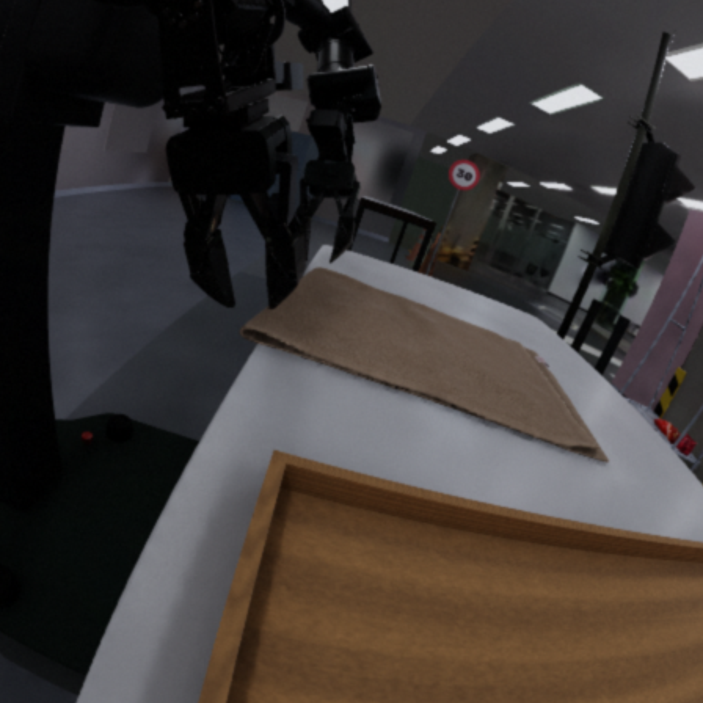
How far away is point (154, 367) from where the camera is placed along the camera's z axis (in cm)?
170.3

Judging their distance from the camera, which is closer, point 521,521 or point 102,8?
point 521,521

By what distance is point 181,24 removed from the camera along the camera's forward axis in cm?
17.0

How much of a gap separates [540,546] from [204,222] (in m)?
0.333

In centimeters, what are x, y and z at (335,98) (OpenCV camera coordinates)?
(-2.9, -45.6, 64.6)

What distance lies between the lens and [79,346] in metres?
1.655

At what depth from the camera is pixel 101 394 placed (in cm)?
140.8

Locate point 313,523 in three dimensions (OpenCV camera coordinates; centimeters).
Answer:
(-1.9, 8.3, 18.7)

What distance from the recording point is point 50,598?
438 millimetres

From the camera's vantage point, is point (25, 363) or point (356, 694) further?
point (25, 363)

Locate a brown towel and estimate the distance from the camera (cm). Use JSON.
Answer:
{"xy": [320, 324], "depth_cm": 43.2}

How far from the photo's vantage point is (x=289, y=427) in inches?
10.53

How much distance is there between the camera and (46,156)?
0.428 metres

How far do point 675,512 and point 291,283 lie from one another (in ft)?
1.454

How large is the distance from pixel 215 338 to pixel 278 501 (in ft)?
6.849

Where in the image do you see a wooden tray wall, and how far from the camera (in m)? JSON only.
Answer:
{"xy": [225, 659], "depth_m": 0.098}

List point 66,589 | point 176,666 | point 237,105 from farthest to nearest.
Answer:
point 66,589 → point 237,105 → point 176,666

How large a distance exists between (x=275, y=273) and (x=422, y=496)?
213 millimetres

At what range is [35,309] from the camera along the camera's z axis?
20.27 inches
